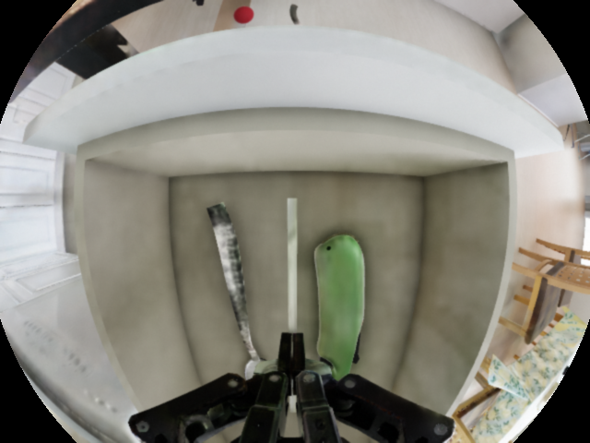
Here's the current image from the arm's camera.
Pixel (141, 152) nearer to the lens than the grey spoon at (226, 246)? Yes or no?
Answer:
yes
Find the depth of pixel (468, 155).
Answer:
0.084m
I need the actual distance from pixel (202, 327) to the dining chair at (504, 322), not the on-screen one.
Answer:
1.693m
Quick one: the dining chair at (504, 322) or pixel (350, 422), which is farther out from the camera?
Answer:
the dining chair at (504, 322)
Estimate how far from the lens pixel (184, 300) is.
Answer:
0.178m
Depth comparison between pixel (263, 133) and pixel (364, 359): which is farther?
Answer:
pixel (364, 359)
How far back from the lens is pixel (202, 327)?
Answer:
0.180m
